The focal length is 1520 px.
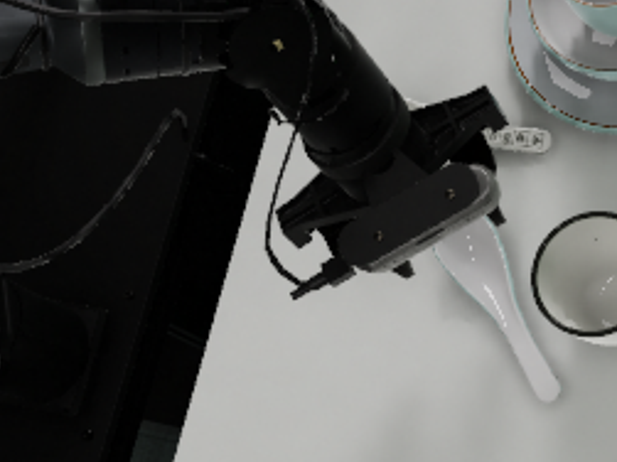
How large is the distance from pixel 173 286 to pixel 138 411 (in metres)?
0.10

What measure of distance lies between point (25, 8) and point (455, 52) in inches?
15.46

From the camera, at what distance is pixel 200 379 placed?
1.05 m

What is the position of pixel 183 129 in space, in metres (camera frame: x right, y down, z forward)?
(-0.089, -0.073, 1.091)

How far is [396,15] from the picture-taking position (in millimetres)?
1075

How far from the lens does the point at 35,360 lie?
1042 millimetres

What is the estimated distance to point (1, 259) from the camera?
3.828 feet

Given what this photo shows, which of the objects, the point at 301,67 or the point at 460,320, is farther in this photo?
the point at 460,320

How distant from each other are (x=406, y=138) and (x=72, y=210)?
0.39 meters

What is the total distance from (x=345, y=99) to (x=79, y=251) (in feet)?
1.31

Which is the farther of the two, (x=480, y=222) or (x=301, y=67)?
(x=480, y=222)

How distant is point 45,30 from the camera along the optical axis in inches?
29.05

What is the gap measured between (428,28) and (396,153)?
0.850 feet

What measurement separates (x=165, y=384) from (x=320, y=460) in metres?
0.72

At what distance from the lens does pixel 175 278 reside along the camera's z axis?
114.2cm

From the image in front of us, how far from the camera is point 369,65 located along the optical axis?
80.8 centimetres

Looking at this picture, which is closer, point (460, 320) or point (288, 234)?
point (288, 234)

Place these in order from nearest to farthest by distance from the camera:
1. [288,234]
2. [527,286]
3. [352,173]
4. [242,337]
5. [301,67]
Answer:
[301,67]
[352,173]
[288,234]
[527,286]
[242,337]

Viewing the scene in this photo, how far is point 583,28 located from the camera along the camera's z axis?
3.248ft

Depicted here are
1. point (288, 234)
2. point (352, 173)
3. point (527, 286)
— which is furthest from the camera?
point (527, 286)

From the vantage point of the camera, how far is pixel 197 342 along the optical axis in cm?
133.3

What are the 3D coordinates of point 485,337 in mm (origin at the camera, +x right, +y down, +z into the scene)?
(114, 69, 971)

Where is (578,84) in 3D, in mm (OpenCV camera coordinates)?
(178, -96, 989)
